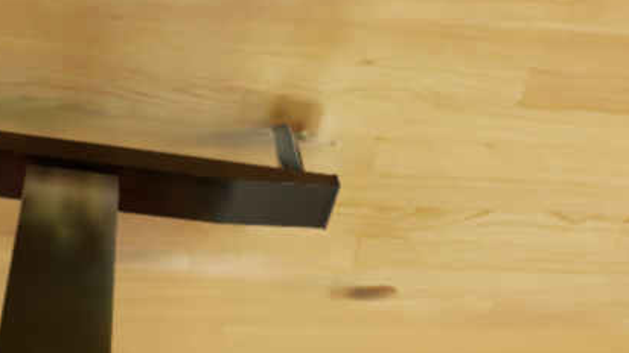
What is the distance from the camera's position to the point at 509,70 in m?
1.24

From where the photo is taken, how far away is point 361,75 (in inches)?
47.79

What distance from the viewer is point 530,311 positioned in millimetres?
1514

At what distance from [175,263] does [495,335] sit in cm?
53.4

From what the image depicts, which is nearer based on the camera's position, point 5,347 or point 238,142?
point 5,347

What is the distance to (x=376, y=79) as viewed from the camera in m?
1.22

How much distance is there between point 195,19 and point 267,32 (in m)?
0.09

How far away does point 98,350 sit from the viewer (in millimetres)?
854

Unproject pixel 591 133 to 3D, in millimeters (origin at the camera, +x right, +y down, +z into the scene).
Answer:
(374, -58, 1319)

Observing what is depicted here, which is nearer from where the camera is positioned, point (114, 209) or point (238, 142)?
point (114, 209)

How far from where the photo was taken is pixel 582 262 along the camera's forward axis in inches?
57.67

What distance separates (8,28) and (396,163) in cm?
53.4

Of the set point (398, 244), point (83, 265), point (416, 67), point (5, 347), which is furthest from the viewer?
point (398, 244)

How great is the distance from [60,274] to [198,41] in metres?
0.36

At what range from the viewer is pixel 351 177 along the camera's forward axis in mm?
1308

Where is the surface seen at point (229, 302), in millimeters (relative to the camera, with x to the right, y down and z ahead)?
(-127, 188, 1417)

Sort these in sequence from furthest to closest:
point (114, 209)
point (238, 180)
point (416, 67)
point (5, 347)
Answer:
point (416, 67)
point (238, 180)
point (114, 209)
point (5, 347)

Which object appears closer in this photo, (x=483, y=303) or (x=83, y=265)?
(x=83, y=265)

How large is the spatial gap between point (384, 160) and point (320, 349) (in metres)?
0.37

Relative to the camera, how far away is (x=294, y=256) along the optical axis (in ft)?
4.53

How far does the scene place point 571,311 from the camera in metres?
1.53

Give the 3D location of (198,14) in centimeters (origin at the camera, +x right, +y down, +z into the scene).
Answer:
(-13.7, -19.3, 113.2)

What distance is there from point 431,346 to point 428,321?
2.24 inches
